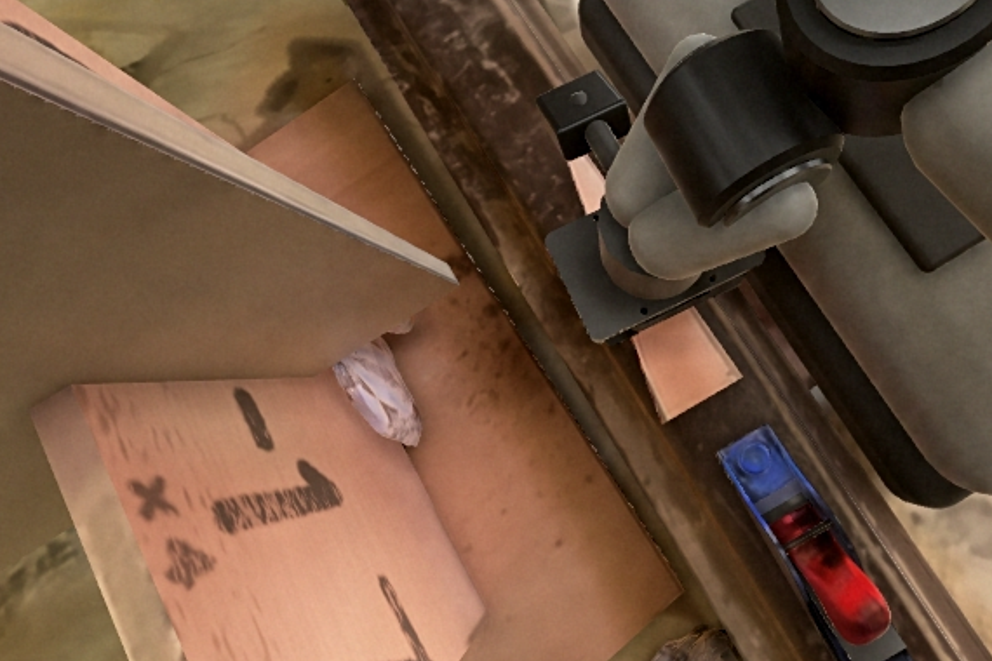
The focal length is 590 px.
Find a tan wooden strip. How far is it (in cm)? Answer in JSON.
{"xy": [670, 369], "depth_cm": 39.1}
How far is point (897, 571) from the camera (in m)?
0.405
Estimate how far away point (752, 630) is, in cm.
41.5
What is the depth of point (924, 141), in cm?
16.7
